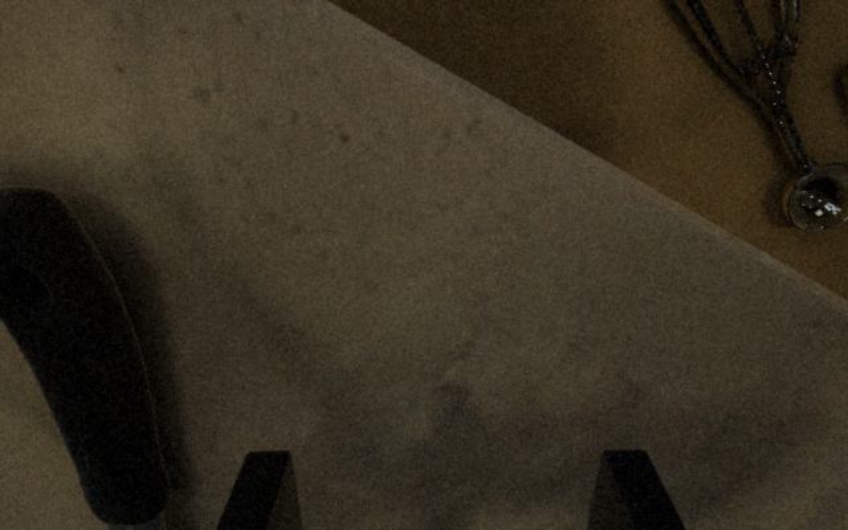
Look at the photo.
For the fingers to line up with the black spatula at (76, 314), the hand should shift 94 millimetres to the left.
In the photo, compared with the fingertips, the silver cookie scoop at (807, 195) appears higher.
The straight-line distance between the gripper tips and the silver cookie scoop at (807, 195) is 342 millimetres.
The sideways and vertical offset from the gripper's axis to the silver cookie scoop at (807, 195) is 240 millimetres to the right and 29 millimetres down.
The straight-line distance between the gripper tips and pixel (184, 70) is 110 millimetres.
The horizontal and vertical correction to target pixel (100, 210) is 93 millimetres to the left and 27 millimetres up.
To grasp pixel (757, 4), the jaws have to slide right.
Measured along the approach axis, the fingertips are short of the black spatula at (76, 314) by 45 millimetres.
